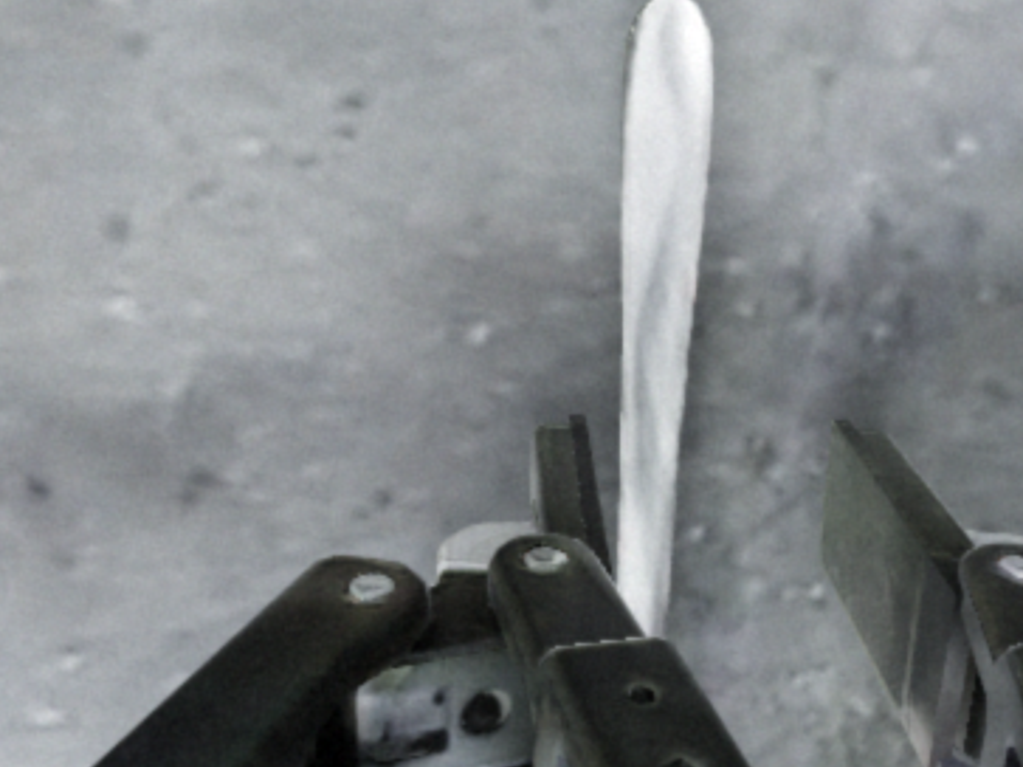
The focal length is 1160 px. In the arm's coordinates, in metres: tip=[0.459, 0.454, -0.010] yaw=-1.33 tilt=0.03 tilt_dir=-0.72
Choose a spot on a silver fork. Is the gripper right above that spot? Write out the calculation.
Silver fork: pixel (683, 86)
Going straight down, the gripper lands at: (690, 461)
Offset right in the image ≈ -0.005 m
Offset up in the image ≈ 0.057 m
Image right, in the arm's axes = (cos(yaw), sin(yaw)) = (cos(-1.33), sin(-1.33)) = (0.238, -0.971)
Image up, in the arm's axes = (-sin(yaw), cos(yaw)) = (0.971, 0.238)
Move = offset right × image right + offset up × image up = -0.005 × (0.238, -0.971) + 0.057 × (0.971, 0.238) = (0.054, 0.018) m
Target = tip + move = (0.459, 0.454) + (0.054, 0.018) = (0.513, 0.472) m
Length of the move = √(0.054² + 0.018²) = 0.057 m
Lined up (within 0.02 m)? 0.057 ≥ 0.02, so no
